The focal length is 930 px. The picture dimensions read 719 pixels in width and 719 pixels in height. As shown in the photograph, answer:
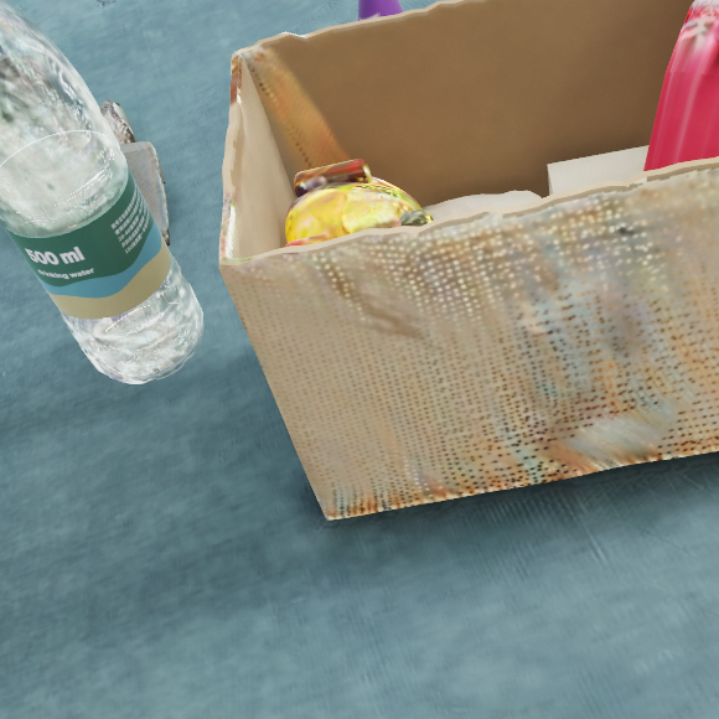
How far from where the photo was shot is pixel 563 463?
1.285ft

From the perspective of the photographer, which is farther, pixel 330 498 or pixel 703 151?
pixel 330 498

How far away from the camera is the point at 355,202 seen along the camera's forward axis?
372mm

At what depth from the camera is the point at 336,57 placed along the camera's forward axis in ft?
1.30

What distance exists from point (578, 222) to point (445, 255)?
0.144ft

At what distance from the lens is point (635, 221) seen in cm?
29.9

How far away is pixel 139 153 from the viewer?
593 millimetres

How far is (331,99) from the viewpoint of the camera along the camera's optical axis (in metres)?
0.41

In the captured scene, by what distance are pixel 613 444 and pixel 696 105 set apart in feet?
0.45

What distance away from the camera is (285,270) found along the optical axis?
31.0 cm

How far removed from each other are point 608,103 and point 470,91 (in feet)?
0.20

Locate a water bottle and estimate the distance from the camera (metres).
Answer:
(129, 336), 0.473 metres

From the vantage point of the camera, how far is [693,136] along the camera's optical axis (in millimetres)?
346

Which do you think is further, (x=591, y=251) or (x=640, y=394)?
(x=640, y=394)

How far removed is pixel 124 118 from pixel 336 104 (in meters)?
0.30

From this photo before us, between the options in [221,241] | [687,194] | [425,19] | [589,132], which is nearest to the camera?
[687,194]

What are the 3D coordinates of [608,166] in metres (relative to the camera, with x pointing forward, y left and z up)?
(0.416, -0.112, 0.086)

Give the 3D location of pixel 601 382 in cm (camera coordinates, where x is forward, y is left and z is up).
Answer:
(35.4, -9.5, -0.9)
